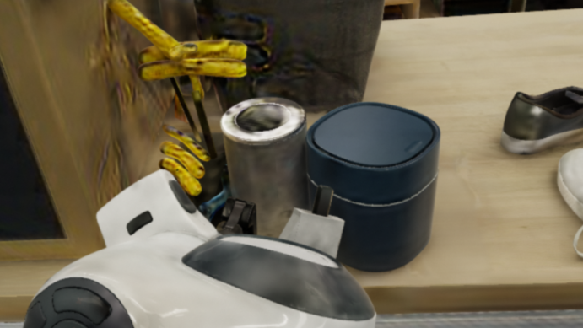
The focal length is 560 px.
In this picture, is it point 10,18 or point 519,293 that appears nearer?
point 10,18

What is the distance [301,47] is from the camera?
881mm

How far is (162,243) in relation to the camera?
0.334 metres

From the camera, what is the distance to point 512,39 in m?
1.132

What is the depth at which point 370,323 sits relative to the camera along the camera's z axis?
296 mm

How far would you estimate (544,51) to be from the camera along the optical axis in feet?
3.513

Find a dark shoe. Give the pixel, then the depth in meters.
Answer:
(581, 122), 0.778 meters

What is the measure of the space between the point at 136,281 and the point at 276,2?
0.657 m

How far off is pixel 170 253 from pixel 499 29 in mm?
1047

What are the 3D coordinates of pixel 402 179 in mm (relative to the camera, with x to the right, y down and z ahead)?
(108, 15, 550)

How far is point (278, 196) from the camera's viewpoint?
0.609m

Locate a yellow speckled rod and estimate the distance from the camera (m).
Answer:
[169,43], 0.649 m

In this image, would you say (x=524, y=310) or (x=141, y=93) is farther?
(x=141, y=93)

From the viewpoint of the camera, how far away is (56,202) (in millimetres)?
621

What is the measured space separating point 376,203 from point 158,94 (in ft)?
1.589

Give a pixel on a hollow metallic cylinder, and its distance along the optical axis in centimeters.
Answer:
(252, 127), 59.3 centimeters

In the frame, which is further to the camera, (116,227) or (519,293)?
(519,293)

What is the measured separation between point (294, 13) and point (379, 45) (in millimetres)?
348

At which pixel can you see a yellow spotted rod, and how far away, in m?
[150, 73], 0.662 m

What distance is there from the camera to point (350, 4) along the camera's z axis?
847 mm

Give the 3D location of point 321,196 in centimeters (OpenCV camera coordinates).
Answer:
(2.3, 2.5, 42.1)
